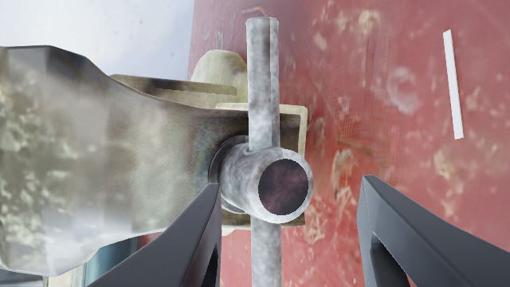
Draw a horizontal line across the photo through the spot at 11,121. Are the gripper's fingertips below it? Yes
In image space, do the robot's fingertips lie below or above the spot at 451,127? Below
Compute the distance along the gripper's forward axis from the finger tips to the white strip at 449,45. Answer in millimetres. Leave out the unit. 81
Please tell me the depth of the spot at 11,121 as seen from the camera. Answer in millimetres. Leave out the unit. 203
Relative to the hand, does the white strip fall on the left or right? right
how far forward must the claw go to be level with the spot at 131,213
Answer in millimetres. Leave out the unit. 59
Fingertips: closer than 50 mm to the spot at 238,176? No
